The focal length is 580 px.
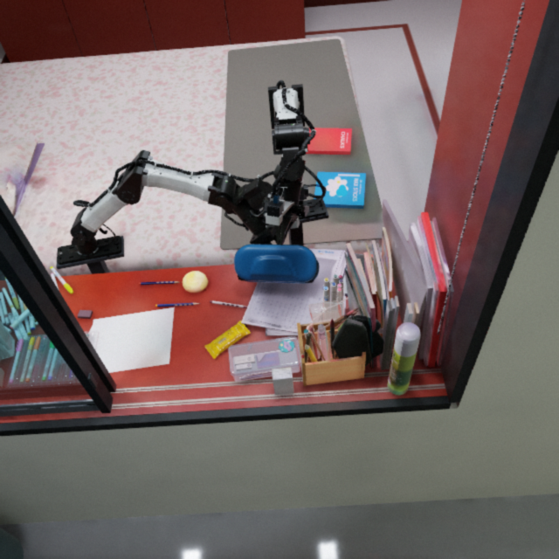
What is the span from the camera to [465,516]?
1.982m

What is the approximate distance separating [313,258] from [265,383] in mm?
351

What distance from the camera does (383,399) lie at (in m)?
1.444

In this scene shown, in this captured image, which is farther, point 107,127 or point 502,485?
point 107,127

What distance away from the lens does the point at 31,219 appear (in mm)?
2401

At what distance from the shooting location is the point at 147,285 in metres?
1.725

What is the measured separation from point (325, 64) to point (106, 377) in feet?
6.996

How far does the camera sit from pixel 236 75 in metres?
2.949

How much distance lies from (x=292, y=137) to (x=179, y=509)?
137.3 cm

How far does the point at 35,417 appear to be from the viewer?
58.26 inches

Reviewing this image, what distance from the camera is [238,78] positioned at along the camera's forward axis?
9.622 ft

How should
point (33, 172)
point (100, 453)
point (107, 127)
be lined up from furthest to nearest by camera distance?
point (107, 127) → point (33, 172) → point (100, 453)

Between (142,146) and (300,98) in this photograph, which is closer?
(300,98)

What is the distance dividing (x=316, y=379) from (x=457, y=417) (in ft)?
1.244

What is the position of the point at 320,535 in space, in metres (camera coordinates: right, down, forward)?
(0.142, 0.878, 1.975)

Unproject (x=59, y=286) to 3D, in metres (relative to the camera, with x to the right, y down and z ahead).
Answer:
(-0.665, 0.020, 1.746)

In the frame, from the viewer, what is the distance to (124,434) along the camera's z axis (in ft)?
4.935
